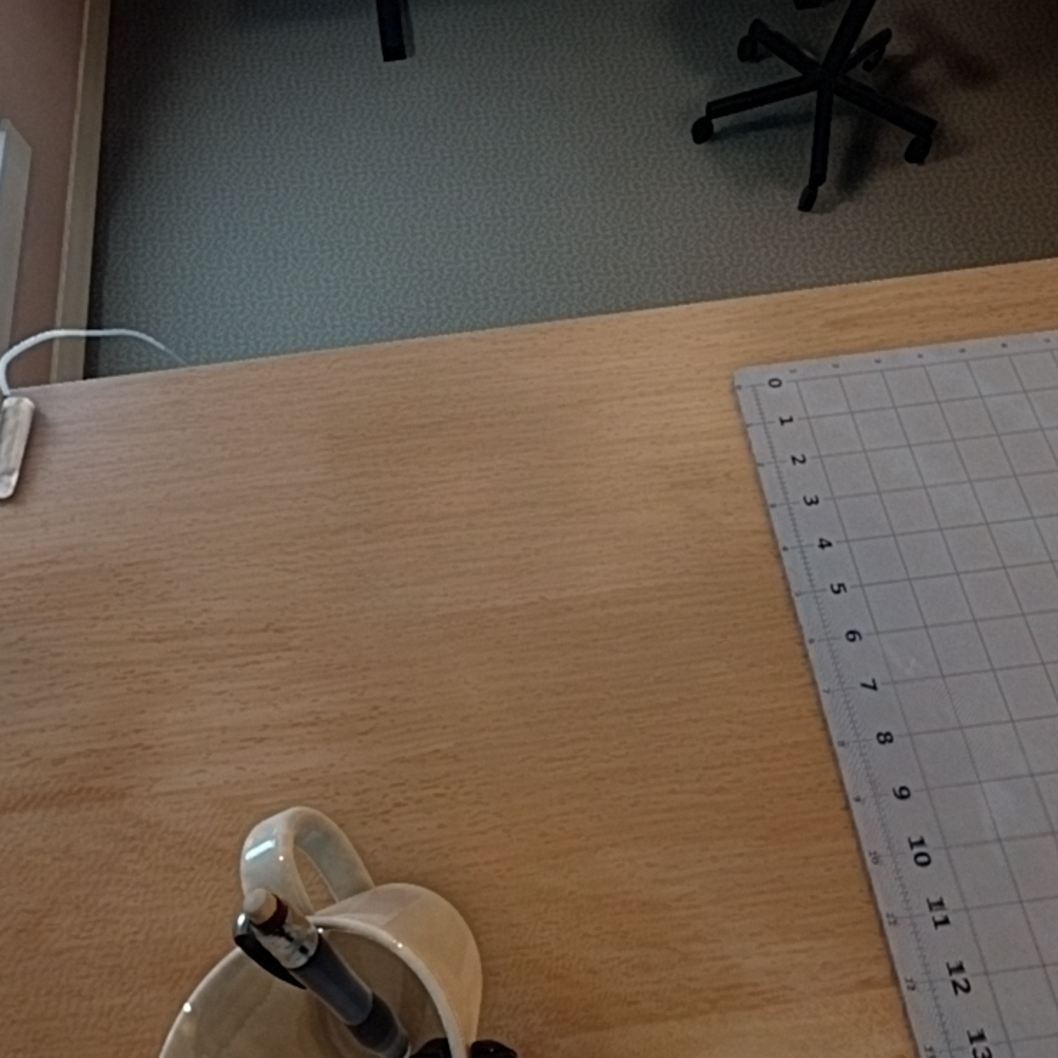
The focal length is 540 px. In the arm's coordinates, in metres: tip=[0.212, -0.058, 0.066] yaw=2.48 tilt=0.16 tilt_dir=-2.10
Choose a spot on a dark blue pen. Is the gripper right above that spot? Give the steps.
Dark blue pen: at (358, 1008)
Going straight down, the gripper lands at: (503, 936)
Offset right in the image ≈ -0.041 m
Offset up in the image ≈ 0.007 m (as if seen from straight overhead; perspective puts the point's pixel below the landing spot)
Image right, in the arm's axes = (cos(yaw), sin(yaw)) = (cos(2.48), sin(2.48)) = (-0.789, 0.614)
Image up, in the arm's axes = (-sin(yaw), cos(yaw)) = (-0.614, -0.789)
Move = offset right × image right + offset up × image up = -0.041 × (-0.789, 0.614) + 0.007 × (-0.614, -0.789) = (0.028, -0.031) m
Target = tip + move = (0.212, -0.058) + (0.028, -0.031) = (0.240, -0.089) m
Distance to move = √(0.028² + (-0.031)²) = 0.042 m
Lined up (within 0.02 m)? 0.042 ≥ 0.02, so no
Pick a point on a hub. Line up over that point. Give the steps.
Hub: at (15, 448)
Going straight down, the gripper lands at: (503, 936)
Offset right in the image ≈ -0.281 m
Offset up in the image ≈ 0.250 m
Image right, in the arm's axes = (cos(yaw), sin(yaw)) = (cos(2.48), sin(2.48)) = (-0.789, 0.614)
Image up, in the arm's axes = (-sin(yaw), cos(yaw)) = (-0.614, -0.789)
Move = offset right × image right + offset up × image up = -0.281 × (-0.789, 0.614) + 0.250 × (-0.614, -0.789) = (0.068, -0.370) m
Target = tip + move = (0.212, -0.058) + (0.068, -0.370) = (0.280, -0.428) m
Distance to move = √(0.068² + (-0.370)²) = 0.376 m
Already lined up (within 0.02 m)? 0.376 ≥ 0.02, so no
